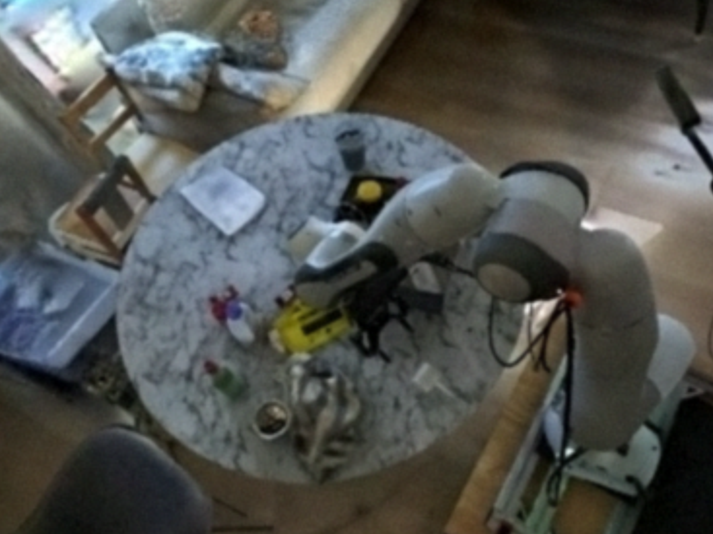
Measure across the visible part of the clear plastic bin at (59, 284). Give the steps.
True size ≈ 47.0 cm
Edge pixels: (24, 359), (61, 246)
Apparent size = sqrt((61 - 24)^2 + (359 - 246)^2) = 119 px
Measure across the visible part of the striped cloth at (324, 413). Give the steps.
True size ≈ 14.5 cm
Edge pixels: (293, 424), (359, 403)
Apparent size = sqrt((359 - 293)^2 + (424 - 403)^2) = 69 px
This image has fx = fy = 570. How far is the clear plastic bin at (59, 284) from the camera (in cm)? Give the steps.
Depth = focal length * true size / apparent size = 570 * 47.0 / 119 = 225.1 cm
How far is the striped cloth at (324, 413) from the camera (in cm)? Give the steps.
Depth = focal length * true size / apparent size = 570 * 14.5 / 69 = 119.8 cm
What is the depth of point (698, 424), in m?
1.191
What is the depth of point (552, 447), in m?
1.167
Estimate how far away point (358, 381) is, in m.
1.299
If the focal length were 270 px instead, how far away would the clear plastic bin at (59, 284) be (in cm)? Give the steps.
Depth = focal length * true size / apparent size = 270 * 47.0 / 119 = 106.6 cm
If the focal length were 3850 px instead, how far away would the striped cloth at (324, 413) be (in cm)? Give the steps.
Depth = focal length * true size / apparent size = 3850 * 14.5 / 69 = 809.1 cm
